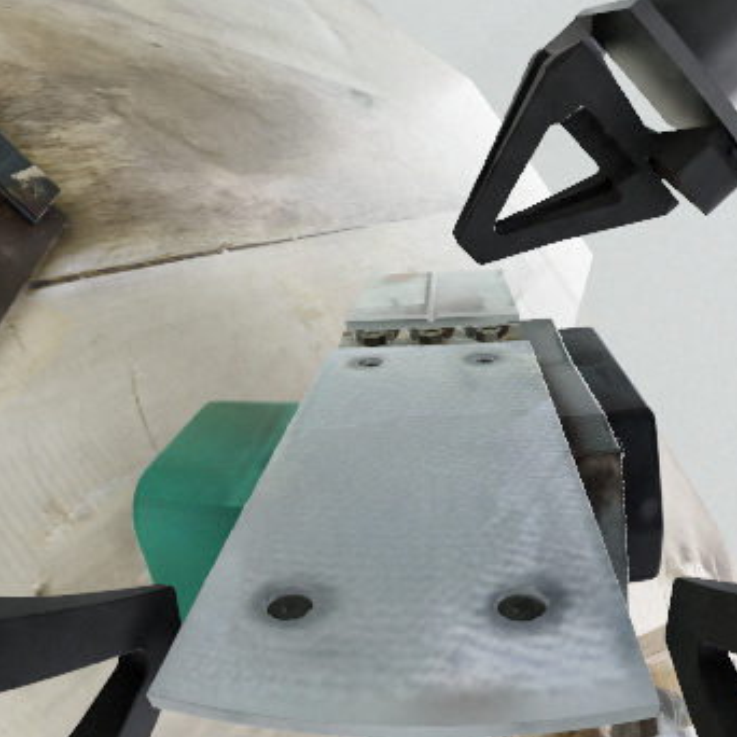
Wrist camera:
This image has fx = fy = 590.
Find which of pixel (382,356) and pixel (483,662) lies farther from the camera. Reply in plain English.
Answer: pixel (382,356)
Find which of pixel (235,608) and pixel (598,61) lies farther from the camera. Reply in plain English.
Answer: pixel (598,61)
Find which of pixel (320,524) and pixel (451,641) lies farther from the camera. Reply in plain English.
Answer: pixel (320,524)
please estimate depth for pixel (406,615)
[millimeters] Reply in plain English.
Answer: Its depth is about 95 mm.
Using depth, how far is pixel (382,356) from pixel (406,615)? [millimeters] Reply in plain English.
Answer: They're about 124 mm apart.
